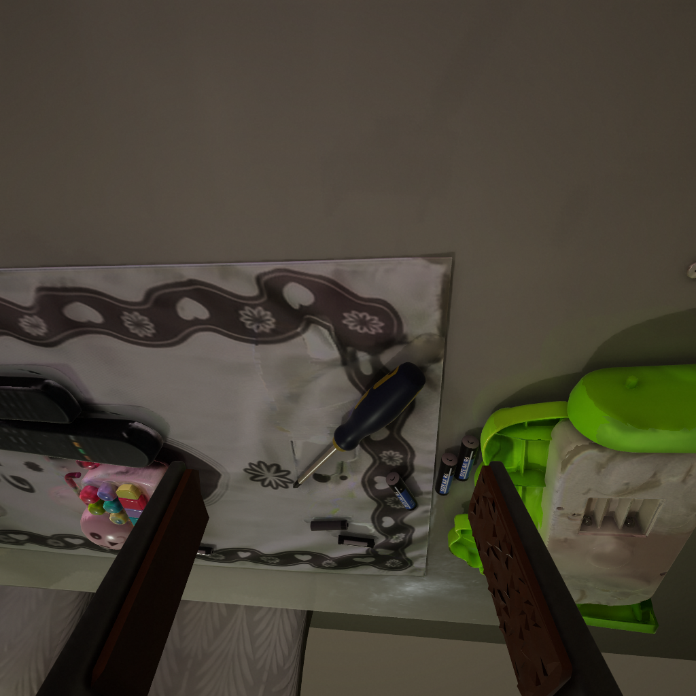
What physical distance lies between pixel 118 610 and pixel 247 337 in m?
0.204

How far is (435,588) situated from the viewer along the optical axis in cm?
51.6

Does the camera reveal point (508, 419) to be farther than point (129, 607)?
Yes

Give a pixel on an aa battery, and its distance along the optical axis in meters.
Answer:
(399, 485), 0.344 meters

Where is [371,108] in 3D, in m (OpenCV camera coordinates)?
(0.011, -0.117, 0.177)

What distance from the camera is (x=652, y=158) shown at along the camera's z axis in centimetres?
17.9

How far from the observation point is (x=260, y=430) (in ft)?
1.096

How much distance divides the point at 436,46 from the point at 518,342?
17.6cm

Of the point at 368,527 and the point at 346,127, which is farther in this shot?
the point at 368,527

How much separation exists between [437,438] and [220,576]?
46.1 centimetres

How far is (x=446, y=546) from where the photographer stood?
1.434 feet

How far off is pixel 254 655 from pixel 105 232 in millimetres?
873

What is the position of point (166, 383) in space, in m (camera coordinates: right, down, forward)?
(-0.153, 0.030, 0.307)

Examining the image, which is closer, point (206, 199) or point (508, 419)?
point (206, 199)

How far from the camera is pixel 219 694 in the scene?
71.7cm

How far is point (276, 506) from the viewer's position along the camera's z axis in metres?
0.414

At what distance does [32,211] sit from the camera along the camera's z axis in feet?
0.743

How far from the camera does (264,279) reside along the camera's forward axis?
23.8 centimetres

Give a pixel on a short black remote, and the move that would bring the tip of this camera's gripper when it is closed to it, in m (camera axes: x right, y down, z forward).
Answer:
(22, 397), offset (-0.276, -0.002, 0.197)
